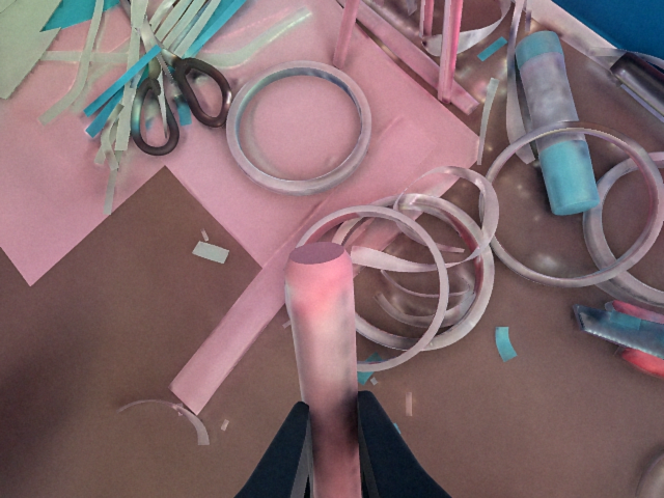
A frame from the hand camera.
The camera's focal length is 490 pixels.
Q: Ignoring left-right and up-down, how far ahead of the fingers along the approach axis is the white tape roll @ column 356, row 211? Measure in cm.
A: 16.2 centimeters forward.
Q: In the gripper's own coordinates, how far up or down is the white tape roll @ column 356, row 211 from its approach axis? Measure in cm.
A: The TCP, moving up or down in the tool frame to center on the white tape roll @ column 356, row 211, needs to go 1.4 centimeters down.
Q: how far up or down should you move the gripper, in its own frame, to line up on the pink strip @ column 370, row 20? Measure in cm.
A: The up/down offset of the pink strip @ column 370, row 20 from the tool axis, in the gripper's own frame, is 7.8 centimeters up.
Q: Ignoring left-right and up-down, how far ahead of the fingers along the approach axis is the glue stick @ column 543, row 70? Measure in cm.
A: 21.6 centimeters forward.
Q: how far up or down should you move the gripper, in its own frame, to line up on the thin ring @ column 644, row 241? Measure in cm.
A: In the tool frame, the vertical correction needed to align with the thin ring @ column 644, row 241 is 2.6 centimeters down.
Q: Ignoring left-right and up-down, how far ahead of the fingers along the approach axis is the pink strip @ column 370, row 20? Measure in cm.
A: 26.8 centimeters forward.
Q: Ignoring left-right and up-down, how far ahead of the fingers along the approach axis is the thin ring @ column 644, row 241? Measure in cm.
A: 14.8 centimeters forward.
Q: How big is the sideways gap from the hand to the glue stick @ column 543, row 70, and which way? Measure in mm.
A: For the glue stick @ column 543, row 70: 124 millimeters to the right.
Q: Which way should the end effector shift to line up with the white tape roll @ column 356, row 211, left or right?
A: From what I can see, right.
